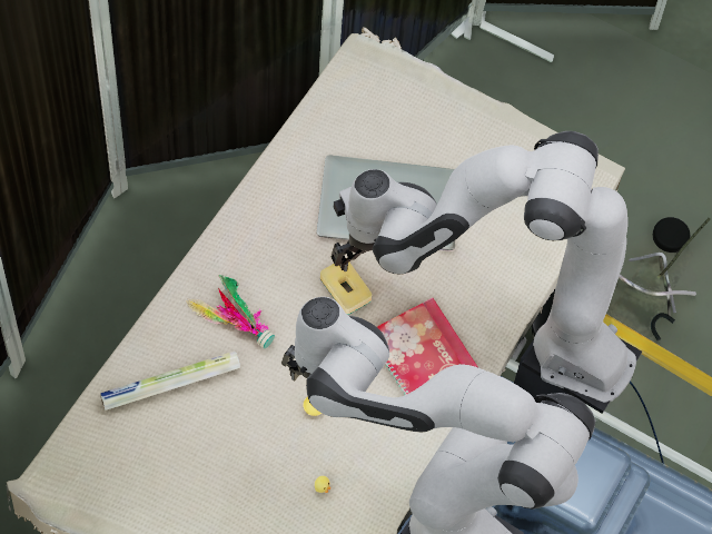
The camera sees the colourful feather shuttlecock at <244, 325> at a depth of thirteen feet.
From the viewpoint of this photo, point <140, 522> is thirteen feet away.
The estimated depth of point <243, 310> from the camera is fourteen feet.
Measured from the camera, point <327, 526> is thirteen feet away.
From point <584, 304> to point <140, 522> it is three feet.
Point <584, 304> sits twelve feet from the camera.
